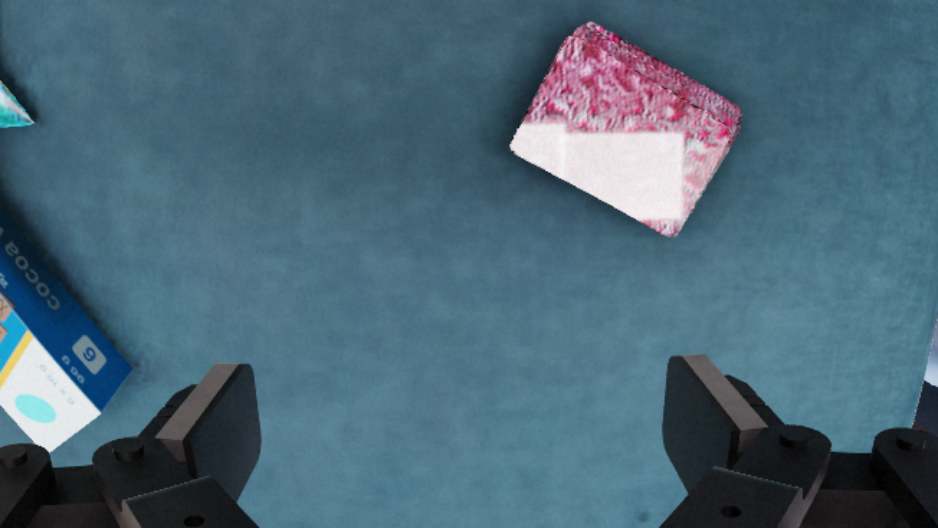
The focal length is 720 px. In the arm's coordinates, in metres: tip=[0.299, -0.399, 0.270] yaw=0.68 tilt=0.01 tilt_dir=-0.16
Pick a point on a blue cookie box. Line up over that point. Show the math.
Blue cookie box: at (72, 367)
Going straight down, the gripper lands at: (455, 219)
Offset right in the image ≈ -0.185 m
Offset up in the image ≈ -0.064 m
Image right, in the arm's axes = (cos(yaw), sin(yaw)) = (cos(0.68), sin(0.68)) = (0.778, 0.629)
Image up, in the arm's axes = (-sin(yaw), cos(yaw)) = (-0.629, 0.778)
Move = offset right · image right + offset up · image up = -0.185 · (0.778, 0.629) + (-0.064) · (-0.629, 0.778) = (-0.104, -0.166) m
Target = tip + move = (0.299, -0.399) + (-0.104, -0.166) = (0.195, -0.565) m
Length of the move = √((-0.104)² + (-0.166)²) = 0.196 m
Lined up to begin with (within 0.02 m)? 0.196 ≥ 0.02, so no
